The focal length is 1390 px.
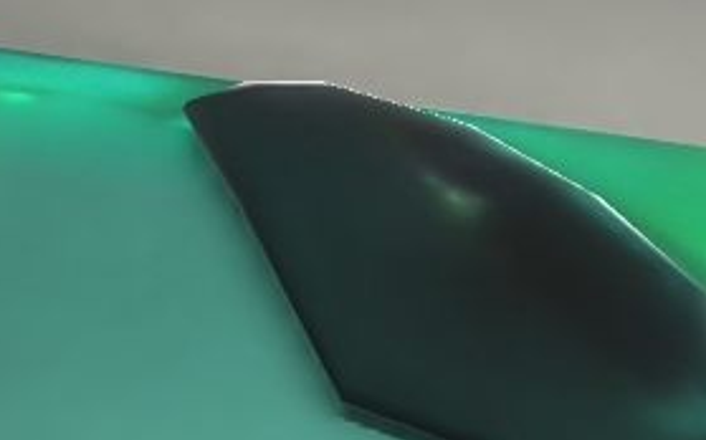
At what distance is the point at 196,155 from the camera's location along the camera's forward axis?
60.2 cm

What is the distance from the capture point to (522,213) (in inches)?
21.10

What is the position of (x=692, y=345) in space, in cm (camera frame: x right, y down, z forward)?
(12.1, 4.5, 49.1)

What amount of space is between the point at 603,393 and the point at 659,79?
1.51m

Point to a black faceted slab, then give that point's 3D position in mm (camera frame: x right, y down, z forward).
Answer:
(464, 337), at (39, 41, 489)

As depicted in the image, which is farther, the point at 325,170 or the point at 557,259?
the point at 325,170

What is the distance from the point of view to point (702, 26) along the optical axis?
202.7 centimetres

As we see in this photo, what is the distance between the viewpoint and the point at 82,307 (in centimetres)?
53.3

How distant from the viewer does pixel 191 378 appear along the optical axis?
1.661 ft

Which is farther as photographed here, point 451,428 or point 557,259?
point 557,259

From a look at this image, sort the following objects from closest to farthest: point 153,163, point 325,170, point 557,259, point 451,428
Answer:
point 451,428, point 557,259, point 325,170, point 153,163

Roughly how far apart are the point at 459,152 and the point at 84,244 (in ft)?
0.50

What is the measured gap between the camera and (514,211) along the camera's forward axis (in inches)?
21.14

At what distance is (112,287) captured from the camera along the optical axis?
0.54m

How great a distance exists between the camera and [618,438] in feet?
1.52

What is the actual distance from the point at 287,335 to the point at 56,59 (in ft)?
0.69

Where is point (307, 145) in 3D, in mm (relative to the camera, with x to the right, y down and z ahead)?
(-18, -30, 567)

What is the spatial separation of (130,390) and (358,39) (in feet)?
5.00
